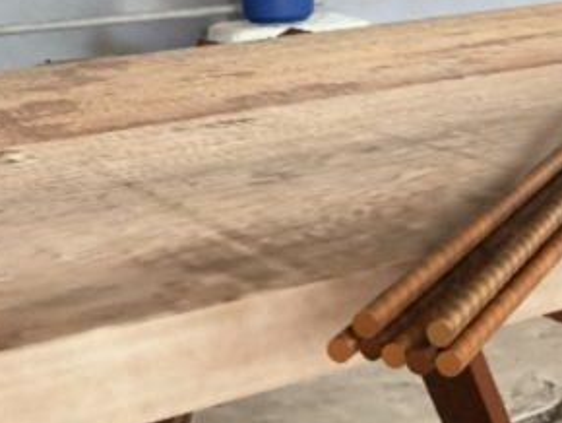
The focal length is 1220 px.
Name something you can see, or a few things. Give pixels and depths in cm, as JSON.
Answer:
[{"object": "straight rusty rod", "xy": [551, 253], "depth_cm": 22.0}, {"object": "rusty rebar rod", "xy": [500, 274], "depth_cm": 19.8}]

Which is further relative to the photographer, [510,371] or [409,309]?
[510,371]

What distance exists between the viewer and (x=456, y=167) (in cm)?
30.2

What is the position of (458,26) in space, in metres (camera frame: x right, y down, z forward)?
(0.083, -0.086, 0.570)

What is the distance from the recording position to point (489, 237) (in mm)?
230

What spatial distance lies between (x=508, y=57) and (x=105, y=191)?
224 mm

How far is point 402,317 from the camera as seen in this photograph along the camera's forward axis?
0.192m

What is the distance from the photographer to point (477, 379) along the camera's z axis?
0.800 metres

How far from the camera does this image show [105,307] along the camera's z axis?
21.5cm

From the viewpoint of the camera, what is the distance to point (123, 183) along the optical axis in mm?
303

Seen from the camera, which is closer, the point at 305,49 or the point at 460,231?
the point at 460,231

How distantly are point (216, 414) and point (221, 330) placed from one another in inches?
64.66

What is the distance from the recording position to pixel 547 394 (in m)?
1.853

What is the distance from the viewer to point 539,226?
0.725 feet

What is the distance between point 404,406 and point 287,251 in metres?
1.625

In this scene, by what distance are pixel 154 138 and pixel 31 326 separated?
0.499ft

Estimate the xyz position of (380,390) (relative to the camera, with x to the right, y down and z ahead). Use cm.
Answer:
(15.1, 27.2, 188.7)
